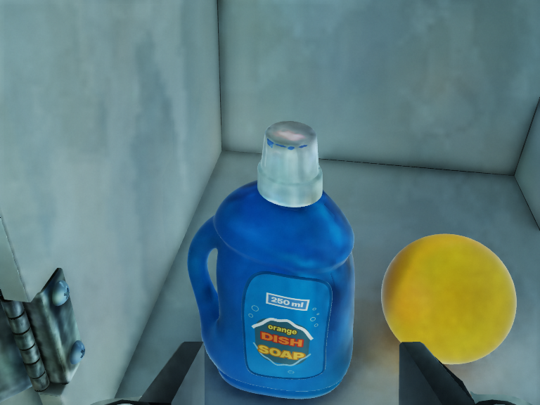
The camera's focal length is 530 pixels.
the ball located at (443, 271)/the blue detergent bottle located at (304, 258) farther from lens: ball
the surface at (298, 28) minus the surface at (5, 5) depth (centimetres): 24.1
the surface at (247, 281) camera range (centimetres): 20.8
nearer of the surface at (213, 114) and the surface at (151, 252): surface at (151, 252)
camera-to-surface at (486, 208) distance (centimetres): 38.2
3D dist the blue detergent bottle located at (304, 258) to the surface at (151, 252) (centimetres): 11.3
